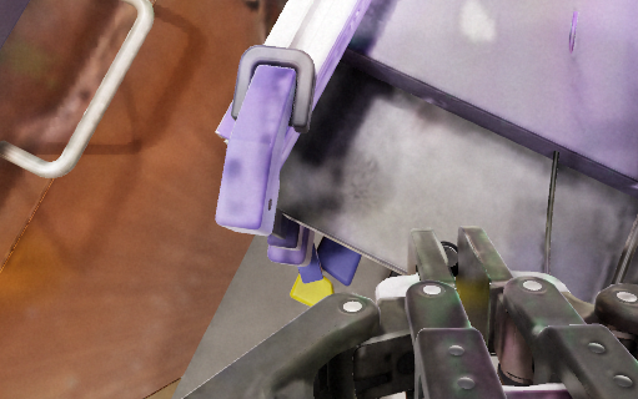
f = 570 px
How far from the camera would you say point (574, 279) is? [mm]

253 mm

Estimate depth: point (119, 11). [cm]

31.8 cm

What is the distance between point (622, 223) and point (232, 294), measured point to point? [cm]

88.7 cm

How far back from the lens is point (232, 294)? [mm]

1072 mm

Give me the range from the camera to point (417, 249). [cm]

15.3 cm

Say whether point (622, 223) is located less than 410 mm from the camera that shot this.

yes

